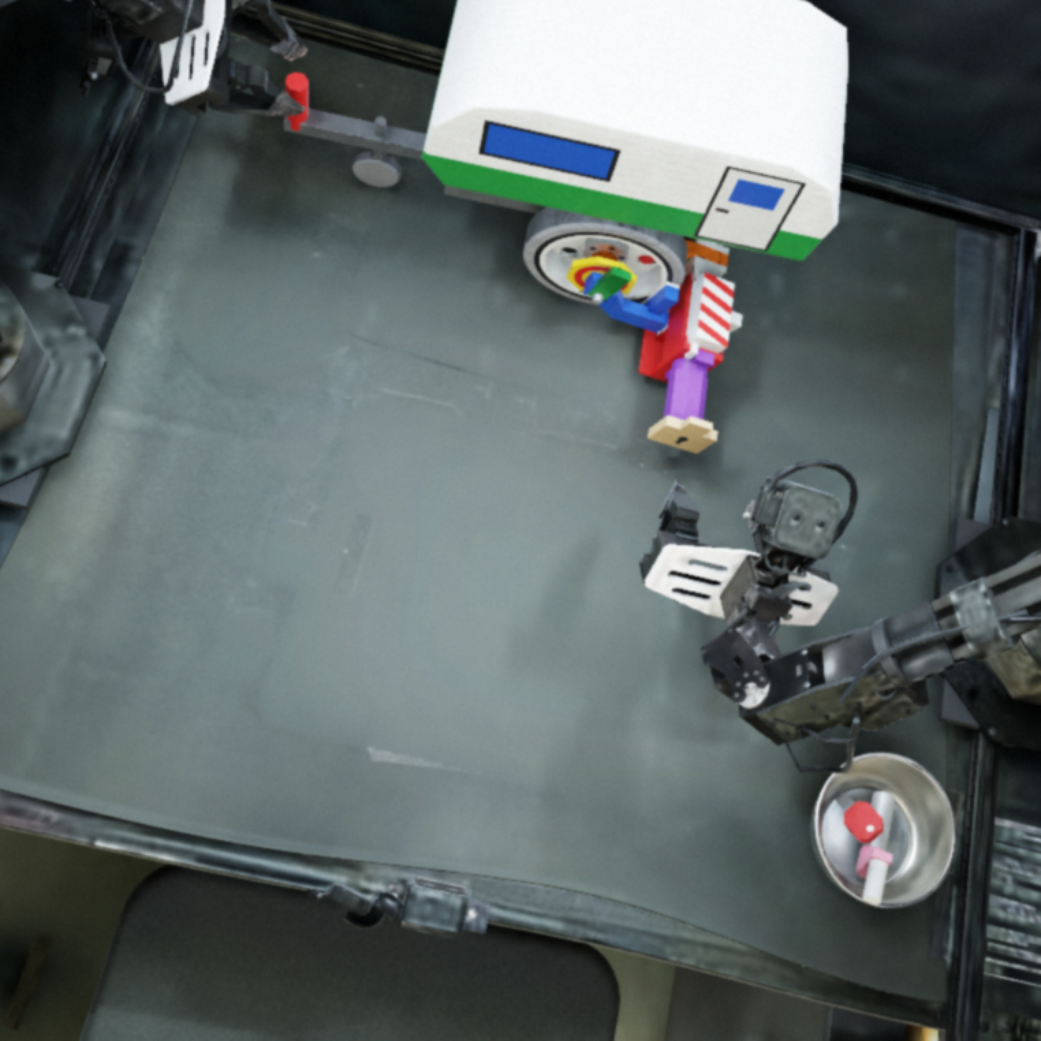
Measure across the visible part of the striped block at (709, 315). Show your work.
True span ≈ 6.8 cm
Opposite edges: (706, 349), (714, 276)
Apparent span = sqrt((714 - 706)^2 + (349 - 276)^2) = 73 px
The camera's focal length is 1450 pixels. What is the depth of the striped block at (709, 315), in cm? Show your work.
Distance = focal length * true span / apparent span = 1450 * 6.8 / 73 = 135.1 cm
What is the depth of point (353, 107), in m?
1.383
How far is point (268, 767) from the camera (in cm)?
111.8
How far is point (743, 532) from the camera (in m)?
1.288
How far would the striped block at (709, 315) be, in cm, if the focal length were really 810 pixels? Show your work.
Distance = focal length * true span / apparent span = 810 * 6.8 / 73 = 75.5 cm
